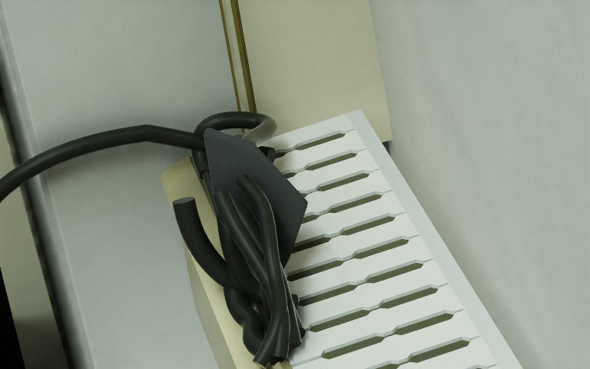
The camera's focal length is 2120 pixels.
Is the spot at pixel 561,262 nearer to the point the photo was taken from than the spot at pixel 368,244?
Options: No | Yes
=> Yes
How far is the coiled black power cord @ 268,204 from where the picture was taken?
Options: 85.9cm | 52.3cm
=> 52.3cm
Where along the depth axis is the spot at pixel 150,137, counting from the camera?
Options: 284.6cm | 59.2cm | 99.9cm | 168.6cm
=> 59.2cm
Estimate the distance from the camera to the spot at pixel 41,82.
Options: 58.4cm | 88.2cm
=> 58.4cm
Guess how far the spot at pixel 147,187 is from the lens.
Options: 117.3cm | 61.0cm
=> 61.0cm
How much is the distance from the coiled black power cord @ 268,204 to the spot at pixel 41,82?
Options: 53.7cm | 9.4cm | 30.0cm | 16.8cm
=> 9.4cm
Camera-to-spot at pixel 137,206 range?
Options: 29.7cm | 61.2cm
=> 61.2cm
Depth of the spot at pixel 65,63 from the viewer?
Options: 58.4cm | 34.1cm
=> 58.4cm
